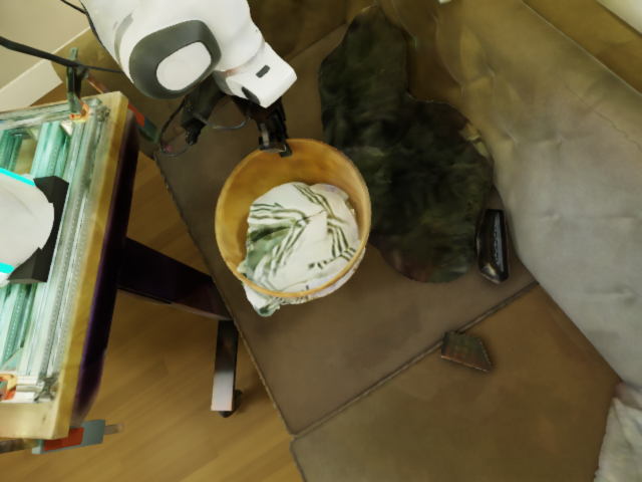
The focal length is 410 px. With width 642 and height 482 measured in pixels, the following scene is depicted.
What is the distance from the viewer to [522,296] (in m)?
0.783

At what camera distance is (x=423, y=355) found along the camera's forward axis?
0.790 m

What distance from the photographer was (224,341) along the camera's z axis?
4.035 feet

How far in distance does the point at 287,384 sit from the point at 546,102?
0.673m

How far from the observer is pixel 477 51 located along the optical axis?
691mm

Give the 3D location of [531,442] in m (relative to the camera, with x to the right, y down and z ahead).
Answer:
(0.355, 0.339, 0.696)

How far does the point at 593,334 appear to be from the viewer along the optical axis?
713 mm

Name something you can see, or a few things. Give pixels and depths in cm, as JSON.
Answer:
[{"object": "small dark flat block", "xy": [468, 346], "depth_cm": 75.4}, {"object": "round orange-tan container", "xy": [230, 222], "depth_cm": 77.9}, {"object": "dark blanket", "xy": [428, 199], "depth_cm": 84.9}, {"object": "dark elongated block", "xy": [494, 250], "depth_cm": 76.7}]

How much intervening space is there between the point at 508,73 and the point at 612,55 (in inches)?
5.43

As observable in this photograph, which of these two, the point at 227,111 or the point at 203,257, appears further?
the point at 227,111

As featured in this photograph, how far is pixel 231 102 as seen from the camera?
1099 mm

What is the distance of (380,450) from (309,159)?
0.551 metres

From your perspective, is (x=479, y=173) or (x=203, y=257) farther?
(x=203, y=257)

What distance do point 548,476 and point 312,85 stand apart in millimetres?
941

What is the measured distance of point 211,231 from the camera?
98.0 centimetres

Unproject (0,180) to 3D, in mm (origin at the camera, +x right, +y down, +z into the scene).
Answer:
(-466, -88, 599)

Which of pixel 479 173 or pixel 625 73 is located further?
pixel 479 173

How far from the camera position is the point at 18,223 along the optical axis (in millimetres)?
597
